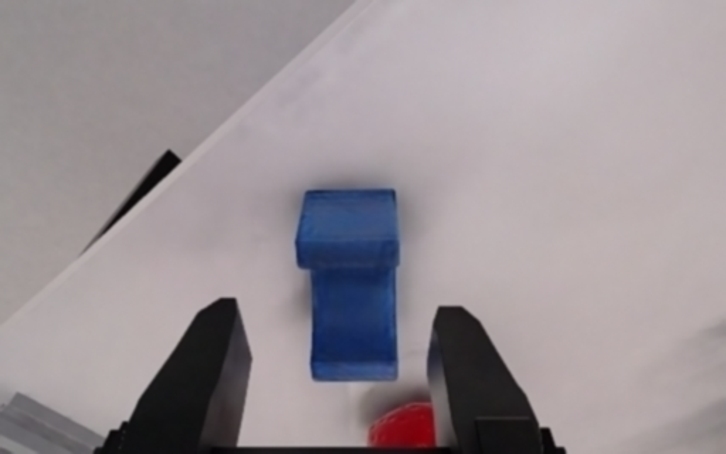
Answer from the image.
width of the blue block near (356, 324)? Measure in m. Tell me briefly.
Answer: The estimated width of the blue block near (356, 324) is 0.029 m.
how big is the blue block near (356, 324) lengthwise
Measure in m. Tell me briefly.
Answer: Measured end to end, the blue block near (356, 324) is approximately 0.065 m.
